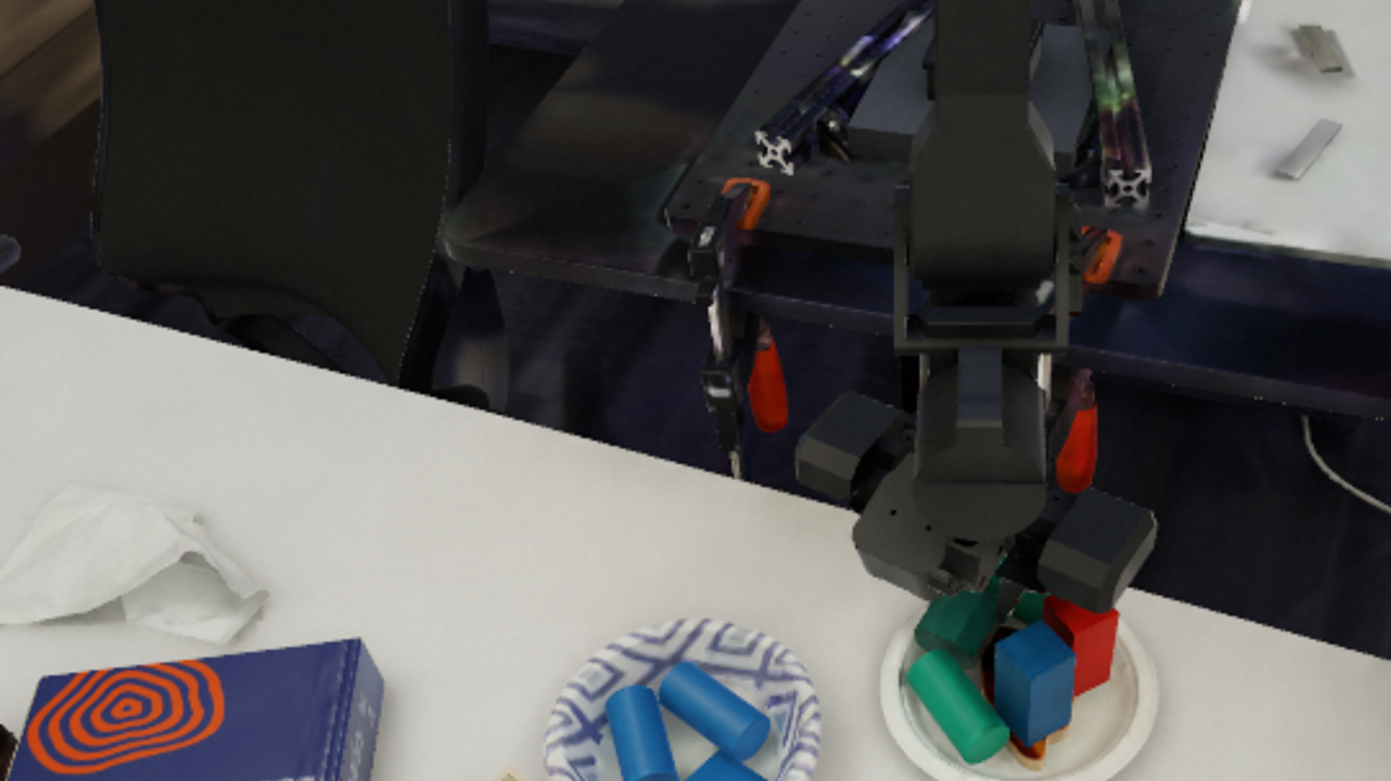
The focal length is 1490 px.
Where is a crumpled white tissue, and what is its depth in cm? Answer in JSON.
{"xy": [135, 555], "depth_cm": 90.0}
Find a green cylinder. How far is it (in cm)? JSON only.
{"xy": [969, 728], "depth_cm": 78.6}
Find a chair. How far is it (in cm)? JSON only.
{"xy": [266, 63], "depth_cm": 123.1}
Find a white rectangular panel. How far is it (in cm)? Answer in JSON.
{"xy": [1325, 168], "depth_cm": 89.2}
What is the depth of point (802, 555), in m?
0.920
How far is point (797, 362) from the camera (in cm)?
215.6
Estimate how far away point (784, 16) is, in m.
1.080
